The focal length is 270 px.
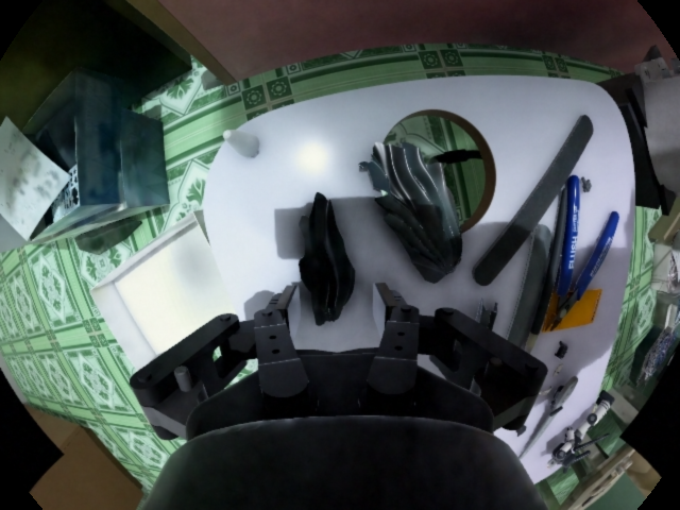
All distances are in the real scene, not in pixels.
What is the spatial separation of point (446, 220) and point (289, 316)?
10.0cm

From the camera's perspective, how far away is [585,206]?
157 millimetres

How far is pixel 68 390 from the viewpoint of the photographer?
0.527 meters

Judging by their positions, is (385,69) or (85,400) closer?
(385,69)

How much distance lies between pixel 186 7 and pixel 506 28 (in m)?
0.469

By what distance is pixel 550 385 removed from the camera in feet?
0.656

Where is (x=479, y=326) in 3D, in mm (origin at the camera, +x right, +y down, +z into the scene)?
(56, 29, 95)

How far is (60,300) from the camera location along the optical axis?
44.6 cm

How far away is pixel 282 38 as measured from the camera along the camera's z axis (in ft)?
0.903

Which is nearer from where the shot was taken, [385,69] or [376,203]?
[376,203]

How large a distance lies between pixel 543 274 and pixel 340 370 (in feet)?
0.593

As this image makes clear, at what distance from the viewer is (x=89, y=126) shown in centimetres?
20.7

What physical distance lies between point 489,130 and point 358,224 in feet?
0.357

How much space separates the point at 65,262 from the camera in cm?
42.3

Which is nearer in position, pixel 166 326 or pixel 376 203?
pixel 376 203

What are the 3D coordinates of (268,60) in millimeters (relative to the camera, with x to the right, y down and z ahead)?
(-108, -295, 324)

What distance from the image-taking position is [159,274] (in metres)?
0.432
